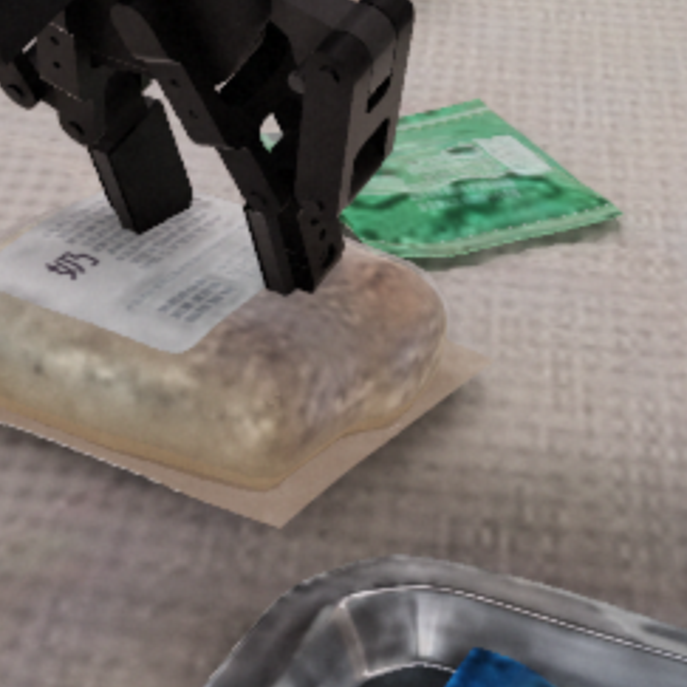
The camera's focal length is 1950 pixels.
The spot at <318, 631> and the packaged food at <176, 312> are 102 millimeters apart.
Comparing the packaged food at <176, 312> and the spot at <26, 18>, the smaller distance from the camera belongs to the spot at <26, 18>.
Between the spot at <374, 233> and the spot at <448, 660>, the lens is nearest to the spot at <448, 660>.
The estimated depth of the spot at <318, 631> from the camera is 419 millimeters.
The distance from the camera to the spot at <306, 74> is 417 millimeters.
